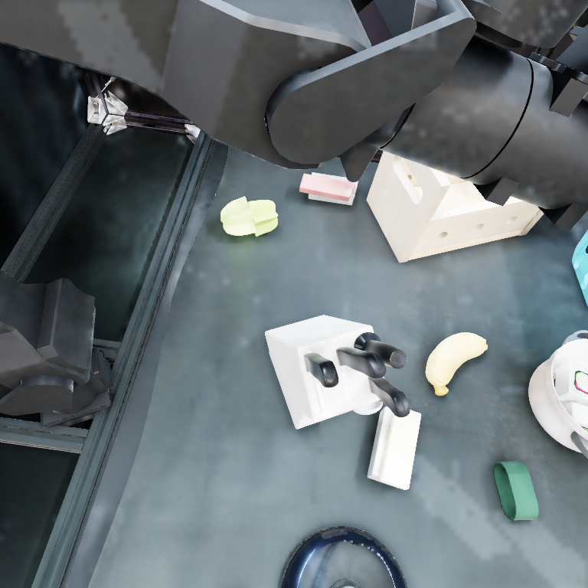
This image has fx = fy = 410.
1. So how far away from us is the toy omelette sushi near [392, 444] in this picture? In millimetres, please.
400 mm
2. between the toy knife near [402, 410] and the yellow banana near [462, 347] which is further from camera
the yellow banana
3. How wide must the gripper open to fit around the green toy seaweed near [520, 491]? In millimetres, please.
35 mm
